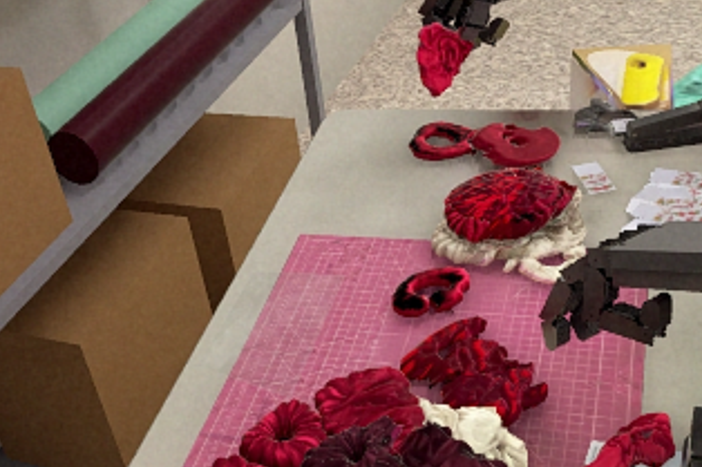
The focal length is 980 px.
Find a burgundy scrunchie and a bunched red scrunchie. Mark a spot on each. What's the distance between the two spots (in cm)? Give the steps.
Burgundy scrunchie: at (343, 454), depth: about 83.1 cm
Bunched red scrunchie: at (443, 63), depth: about 136.6 cm
Offset across the image: about 51.1 cm
Depth offset = 136.6 - 83.1 = 53.5 cm
Distance = sqrt(offset across the image^2 + depth offset^2) = sqrt(51.1^2 + 53.5^2) = 74.0 cm
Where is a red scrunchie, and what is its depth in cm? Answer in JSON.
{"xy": [636, 439], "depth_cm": 94.6}
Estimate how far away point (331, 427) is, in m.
0.94
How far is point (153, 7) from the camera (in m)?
1.93
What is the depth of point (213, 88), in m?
1.83
